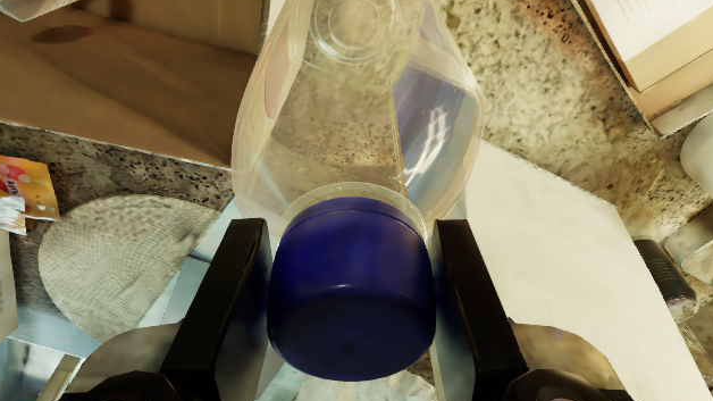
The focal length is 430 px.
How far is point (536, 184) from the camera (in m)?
0.521
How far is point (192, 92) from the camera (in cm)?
40.6
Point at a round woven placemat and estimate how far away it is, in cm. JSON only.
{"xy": [100, 237], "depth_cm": 55.9}
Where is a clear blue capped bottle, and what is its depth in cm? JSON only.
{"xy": [317, 130], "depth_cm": 8.9}
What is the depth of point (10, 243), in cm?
57.6
